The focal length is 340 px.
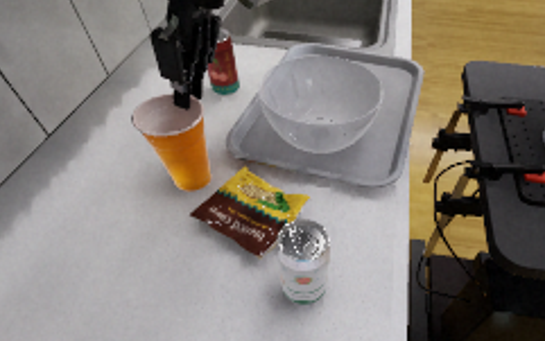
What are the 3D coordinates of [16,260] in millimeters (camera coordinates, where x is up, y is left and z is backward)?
(-135, 327, -484)

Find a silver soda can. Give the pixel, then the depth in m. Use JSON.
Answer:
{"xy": [310, 267], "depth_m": 0.322}

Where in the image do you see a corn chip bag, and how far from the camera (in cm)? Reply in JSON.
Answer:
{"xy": [252, 204], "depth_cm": 47.9}

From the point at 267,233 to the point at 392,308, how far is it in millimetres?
188

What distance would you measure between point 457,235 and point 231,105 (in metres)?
1.226

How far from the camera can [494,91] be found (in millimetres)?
743

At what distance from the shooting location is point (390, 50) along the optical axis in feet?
2.755

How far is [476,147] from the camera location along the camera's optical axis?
0.623 metres

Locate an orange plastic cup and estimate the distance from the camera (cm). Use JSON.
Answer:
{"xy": [175, 127], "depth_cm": 55.3}

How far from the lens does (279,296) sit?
398 millimetres

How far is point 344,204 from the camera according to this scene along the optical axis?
50.3 centimetres

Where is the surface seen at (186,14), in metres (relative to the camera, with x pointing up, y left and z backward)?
(0.154, 0.082, -0.436)

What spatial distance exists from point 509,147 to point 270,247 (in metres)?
0.493

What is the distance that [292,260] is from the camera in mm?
320

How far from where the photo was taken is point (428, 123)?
2.029 metres

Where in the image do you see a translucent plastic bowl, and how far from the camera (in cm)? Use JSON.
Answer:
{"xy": [324, 107], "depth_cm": 66.8}

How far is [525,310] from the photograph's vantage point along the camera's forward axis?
0.649m

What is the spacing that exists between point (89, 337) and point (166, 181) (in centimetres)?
25.5
